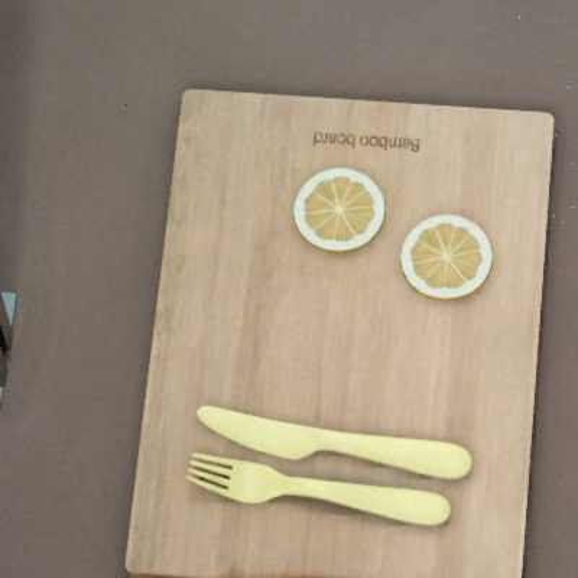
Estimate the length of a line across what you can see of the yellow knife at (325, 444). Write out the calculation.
Actual size ≈ 16.5 cm
Edges: (205, 426), (470, 466)
Size in pixels = √((470 - 205)² + (466 - 426)²) = 268 px
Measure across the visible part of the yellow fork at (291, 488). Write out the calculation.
Actual size ≈ 15.9 cm
Edges: (190, 472), (449, 515)
Size in pixels = √((449 - 190)² + (515 - 472)²) = 263 px
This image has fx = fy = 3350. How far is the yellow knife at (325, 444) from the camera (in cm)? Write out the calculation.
Depth = focal length · actual size / size in pixels = 3350 · 16.5 / 268 = 206.2 cm
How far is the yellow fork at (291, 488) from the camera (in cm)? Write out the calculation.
Depth = focal length · actual size / size in pixels = 3350 · 15.9 / 263 = 202.5 cm
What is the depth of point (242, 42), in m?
2.187
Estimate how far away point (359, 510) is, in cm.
203.6
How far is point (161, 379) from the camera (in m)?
2.072
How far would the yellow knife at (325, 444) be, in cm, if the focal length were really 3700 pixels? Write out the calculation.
Depth = focal length · actual size / size in pixels = 3700 · 16.5 / 268 = 227.8 cm
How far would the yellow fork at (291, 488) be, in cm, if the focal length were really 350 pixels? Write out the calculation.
Depth = focal length · actual size / size in pixels = 350 · 15.9 / 263 = 21.2 cm
